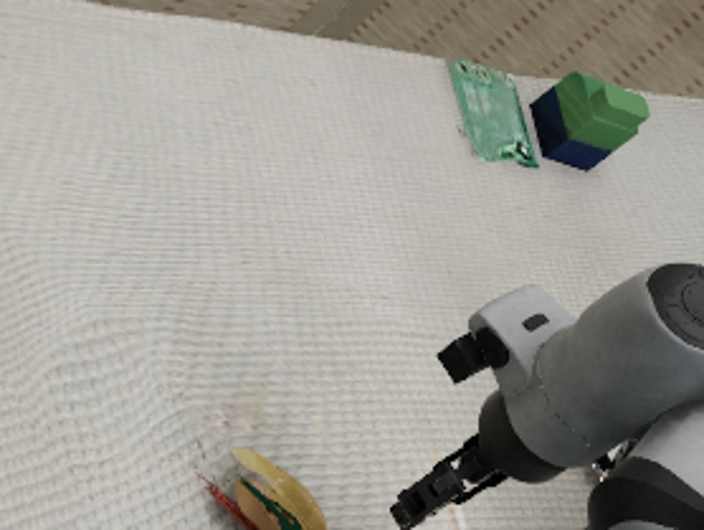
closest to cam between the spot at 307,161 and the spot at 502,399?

spot at 502,399

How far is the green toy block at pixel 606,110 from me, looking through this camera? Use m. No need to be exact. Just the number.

2.2

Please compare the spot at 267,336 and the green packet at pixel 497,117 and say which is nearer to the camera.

spot at 267,336

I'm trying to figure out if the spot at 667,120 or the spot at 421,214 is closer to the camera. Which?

spot at 421,214

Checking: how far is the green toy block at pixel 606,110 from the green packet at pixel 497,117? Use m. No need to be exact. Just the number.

0.1

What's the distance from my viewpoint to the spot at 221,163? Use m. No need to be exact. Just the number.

2.0

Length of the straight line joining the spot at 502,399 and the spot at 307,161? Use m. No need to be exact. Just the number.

0.5

